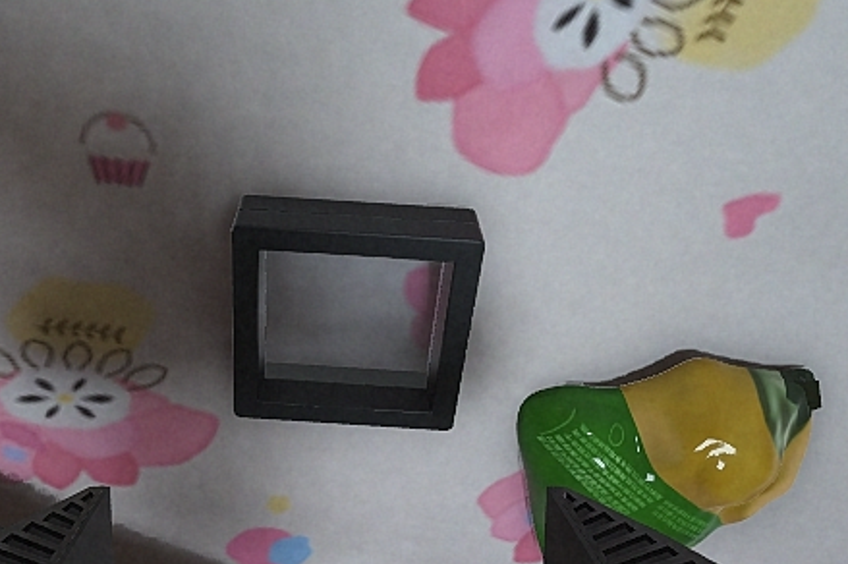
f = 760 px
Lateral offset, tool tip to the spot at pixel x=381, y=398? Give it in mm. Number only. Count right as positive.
17
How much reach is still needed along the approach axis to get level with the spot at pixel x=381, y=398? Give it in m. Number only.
0.057
